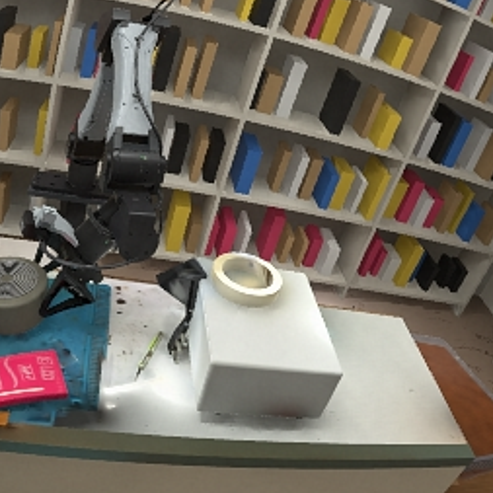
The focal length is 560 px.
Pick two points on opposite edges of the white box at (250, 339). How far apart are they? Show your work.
Actual span ≈ 19.8 cm
Opposite edges: (191, 358), (321, 317)
Span in the image = sqrt((321 - 191)^2 + (358 - 317)^2) = 136 px
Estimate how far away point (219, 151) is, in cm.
207.5
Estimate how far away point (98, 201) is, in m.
1.04
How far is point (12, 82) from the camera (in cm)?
181.1
